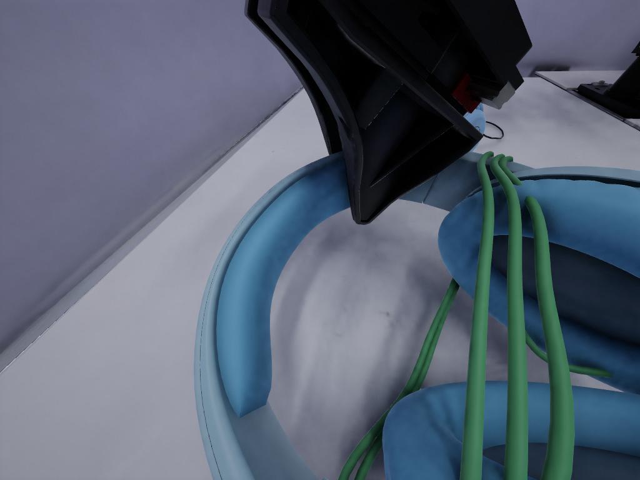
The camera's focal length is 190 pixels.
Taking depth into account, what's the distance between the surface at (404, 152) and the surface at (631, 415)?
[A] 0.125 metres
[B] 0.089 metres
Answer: [A] 0.125 metres
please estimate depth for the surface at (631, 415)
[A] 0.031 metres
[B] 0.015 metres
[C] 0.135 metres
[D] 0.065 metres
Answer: [D] 0.065 metres
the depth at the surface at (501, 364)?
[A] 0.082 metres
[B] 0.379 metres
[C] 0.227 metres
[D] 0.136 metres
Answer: [D] 0.136 metres
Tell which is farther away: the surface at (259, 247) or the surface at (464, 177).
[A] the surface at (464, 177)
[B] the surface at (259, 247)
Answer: [A] the surface at (464, 177)
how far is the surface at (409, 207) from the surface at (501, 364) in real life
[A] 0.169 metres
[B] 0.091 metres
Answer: [A] 0.169 metres
